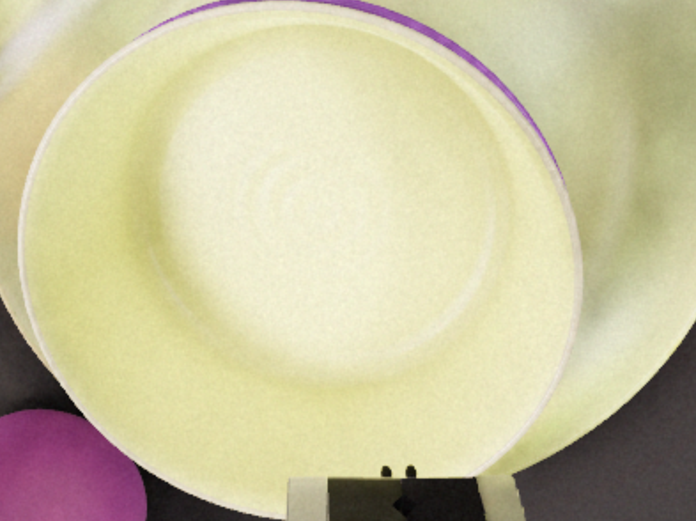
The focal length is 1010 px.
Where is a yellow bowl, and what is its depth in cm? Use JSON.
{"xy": [264, 305], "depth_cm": 26.1}
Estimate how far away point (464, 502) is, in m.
0.123
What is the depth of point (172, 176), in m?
0.251
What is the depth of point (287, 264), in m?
0.256
